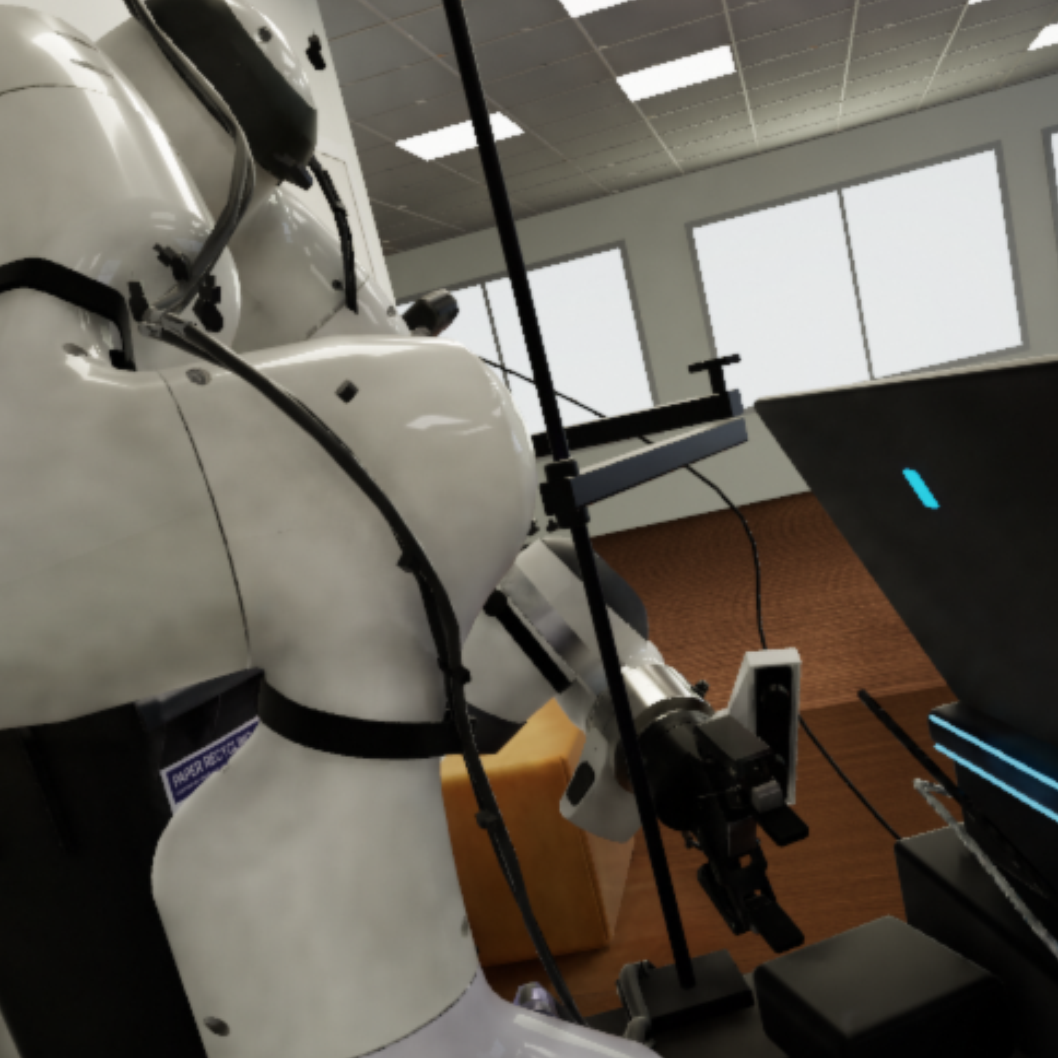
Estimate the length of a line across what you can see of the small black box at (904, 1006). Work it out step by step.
Physical size ≈ 12.5 cm
Edge pixels: (785, 1053), (992, 973)
Apparent size = √((992 − 785)² + (1053 − 973)²) = 222 px
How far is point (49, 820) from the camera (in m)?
1.51
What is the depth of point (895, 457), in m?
0.56
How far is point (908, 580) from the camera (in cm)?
68.1
